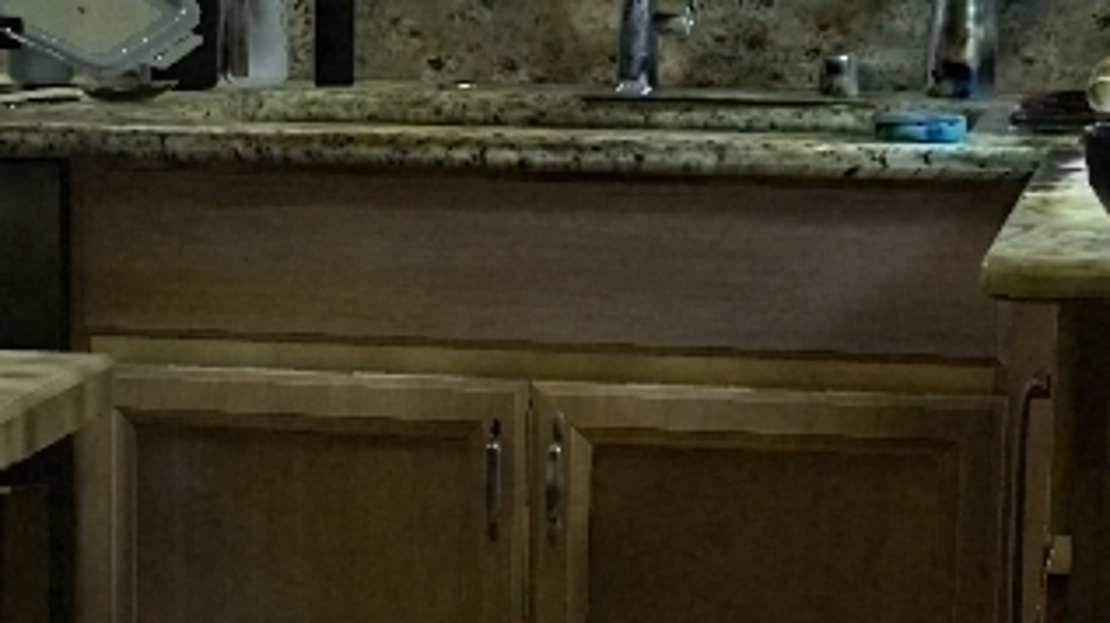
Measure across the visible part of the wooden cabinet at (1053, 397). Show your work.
Physical size ≈ 15.7 cm
Edge pixels: (1047, 535), (1058, 311)
Size in the image = √((1058 − 1047)² + (535 − 311)²) = 224 px
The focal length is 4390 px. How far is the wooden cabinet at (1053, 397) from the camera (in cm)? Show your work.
Depth = focal length × physical size / size in the image = 4390 × 15.7 / 224 = 307.7 cm
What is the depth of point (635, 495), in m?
4.01
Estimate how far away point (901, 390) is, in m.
3.95
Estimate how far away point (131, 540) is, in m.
4.12
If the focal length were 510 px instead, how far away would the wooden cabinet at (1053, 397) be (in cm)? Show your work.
Depth = focal length × physical size / size in the image = 510 × 15.7 / 224 = 35.7 cm
